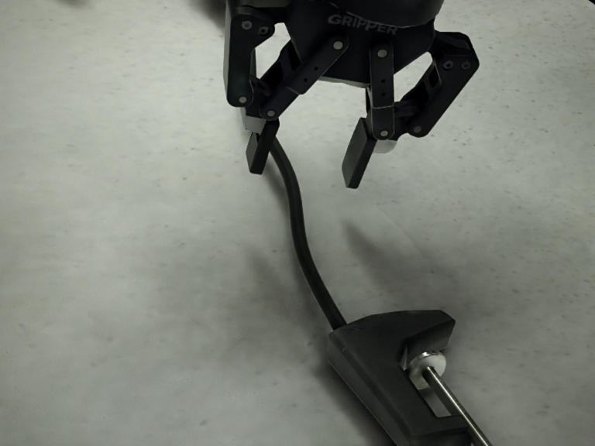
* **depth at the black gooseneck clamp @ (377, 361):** 26.7in
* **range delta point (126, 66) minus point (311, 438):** 9.6in
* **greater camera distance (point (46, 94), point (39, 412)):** point (46, 94)
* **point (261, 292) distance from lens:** 29.5in
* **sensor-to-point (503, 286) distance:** 29.7in
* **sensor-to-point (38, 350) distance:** 28.2in
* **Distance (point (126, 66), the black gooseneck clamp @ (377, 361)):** 13.1in
